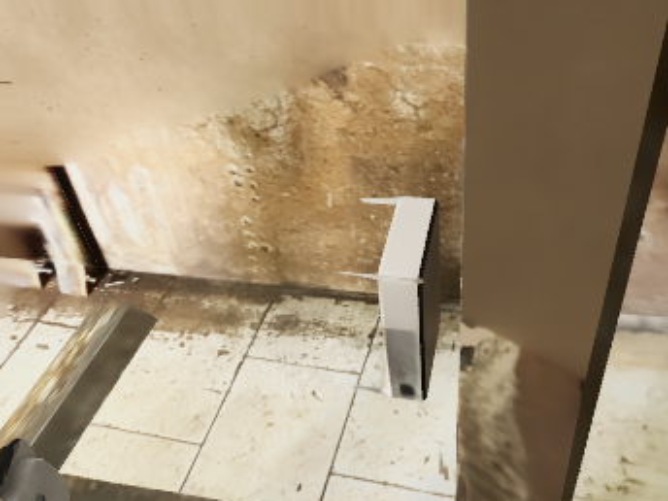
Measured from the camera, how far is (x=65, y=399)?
0.819m

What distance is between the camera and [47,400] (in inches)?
32.15

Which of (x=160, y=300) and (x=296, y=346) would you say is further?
(x=160, y=300)

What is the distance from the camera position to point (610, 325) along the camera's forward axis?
0.643 metres

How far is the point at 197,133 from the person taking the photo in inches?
73.36

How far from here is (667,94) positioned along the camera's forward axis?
47.0 centimetres

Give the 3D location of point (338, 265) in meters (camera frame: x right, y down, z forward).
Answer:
(0.018, 0.044, 2.094)

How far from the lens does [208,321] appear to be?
2.129 metres

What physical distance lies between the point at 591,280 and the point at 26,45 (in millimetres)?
1635

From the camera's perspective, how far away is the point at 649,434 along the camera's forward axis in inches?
66.05

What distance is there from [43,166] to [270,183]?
2.309 ft

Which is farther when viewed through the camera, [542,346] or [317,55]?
[317,55]

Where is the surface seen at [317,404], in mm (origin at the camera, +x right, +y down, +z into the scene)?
(-41, 414, 1862)

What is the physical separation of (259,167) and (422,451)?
34.10 inches

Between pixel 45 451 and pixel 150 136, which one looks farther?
pixel 150 136

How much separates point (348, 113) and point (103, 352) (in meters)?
1.008

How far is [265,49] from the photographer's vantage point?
1.634 m
